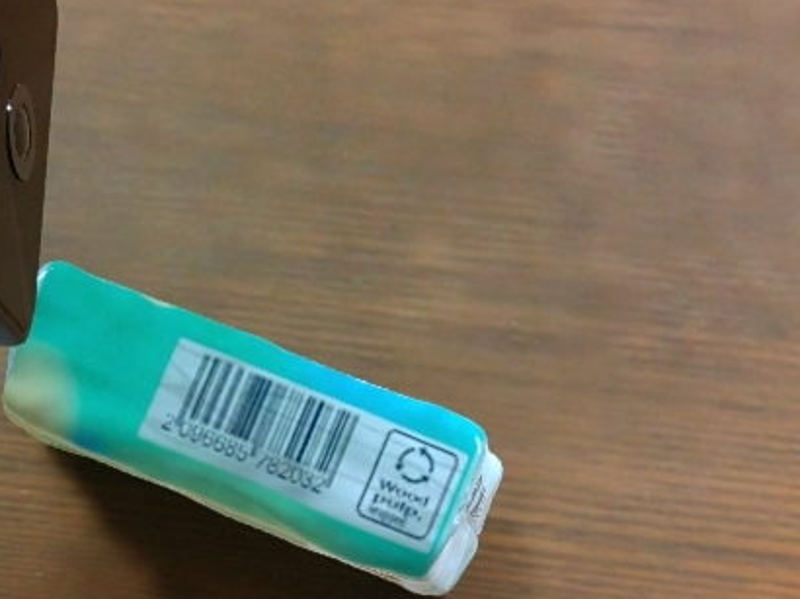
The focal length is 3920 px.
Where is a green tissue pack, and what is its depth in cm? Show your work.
Position in the image: (100, 354)
Opposite edges: (217, 511), (282, 349)
Apparent size = √((282 - 217)² + (511 - 349)²) = 175 px
Real size ≈ 2.7 cm
Depth = focal length · real size / apparent size = 3920 · 2.7 / 175 = 60.5 cm
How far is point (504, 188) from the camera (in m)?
0.658
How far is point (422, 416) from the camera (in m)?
0.581
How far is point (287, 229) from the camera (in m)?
0.655
